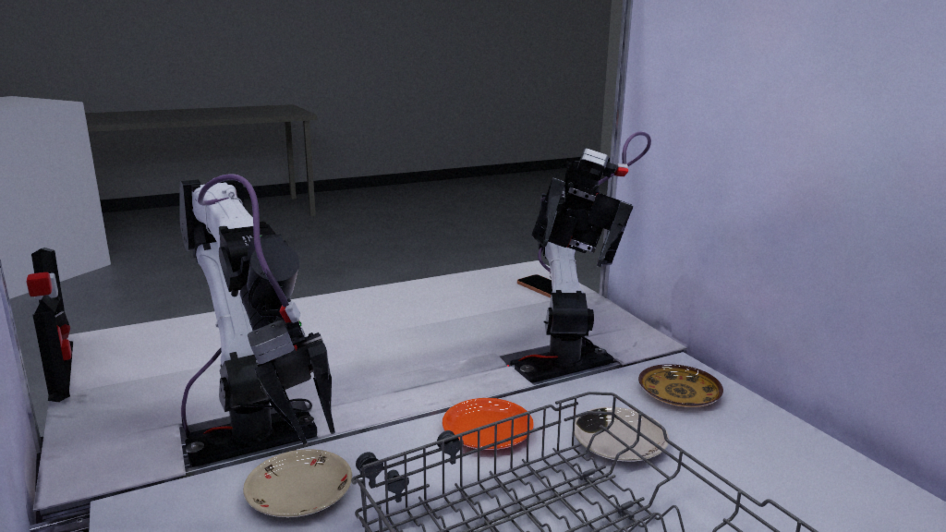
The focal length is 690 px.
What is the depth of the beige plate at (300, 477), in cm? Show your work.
True span ≈ 15.2 cm
Edge pixels: (243, 494), (351, 472)
Apparent span = √((351 - 243)² + (494 - 472)²) = 110 px
Distance = focal length · true span / apparent span = 690 · 15.2 / 110 = 95.3 cm
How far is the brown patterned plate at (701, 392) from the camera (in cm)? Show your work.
True span ≈ 15.1 cm
Edge pixels: (638, 379), (723, 391)
Apparent span = √((723 - 638)² + (391 - 379)²) = 86 px
Distance = focal length · true span / apparent span = 690 · 15.1 / 86 = 121.2 cm
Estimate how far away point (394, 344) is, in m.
1.452
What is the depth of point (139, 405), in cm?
120.9
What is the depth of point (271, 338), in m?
0.756
